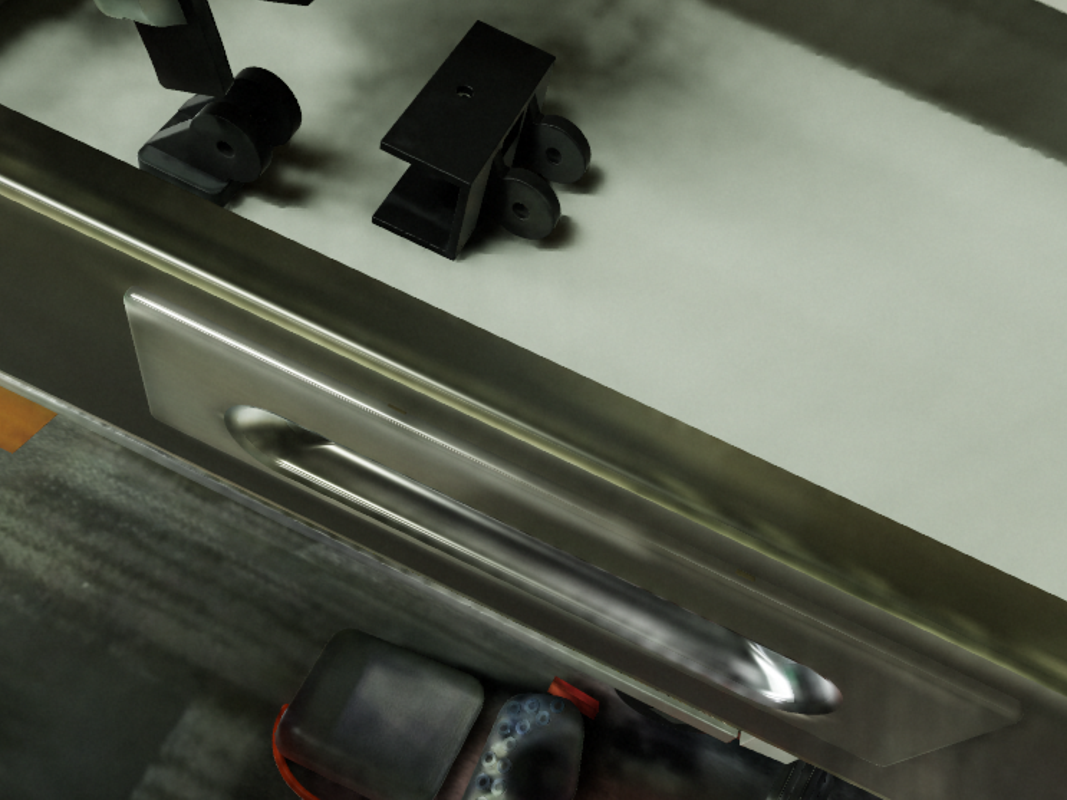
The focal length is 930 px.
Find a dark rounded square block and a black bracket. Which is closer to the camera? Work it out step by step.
Dark rounded square block: pixel (351, 731), depth ≈ 89.8 cm
Black bracket: pixel (441, 210), depth ≈ 31.6 cm
Compare the depths: 31.6 < 89.8
Answer: black bracket
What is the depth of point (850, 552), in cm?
18.1
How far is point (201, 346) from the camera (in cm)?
19.8
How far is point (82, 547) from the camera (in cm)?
100.6
